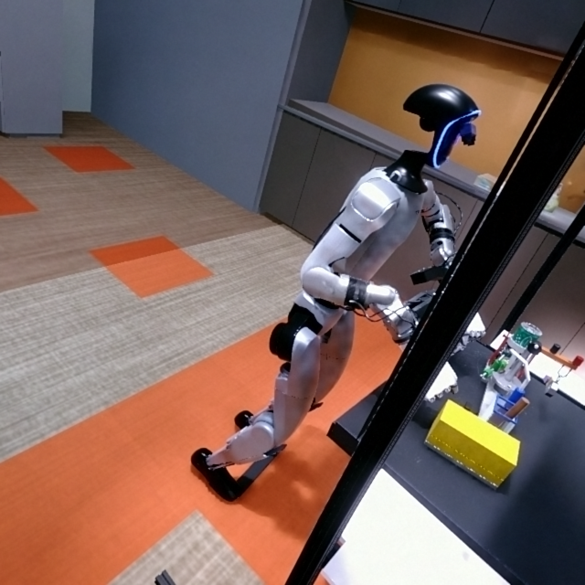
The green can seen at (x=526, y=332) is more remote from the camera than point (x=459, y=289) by 0.676 m.
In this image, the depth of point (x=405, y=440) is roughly 0.866 m.
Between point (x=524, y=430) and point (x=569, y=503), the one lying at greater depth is point (x=524, y=430).
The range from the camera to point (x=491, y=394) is 1.055 m.
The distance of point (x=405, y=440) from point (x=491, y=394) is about 0.325 m.
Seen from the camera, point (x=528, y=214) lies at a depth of 0.343 m.
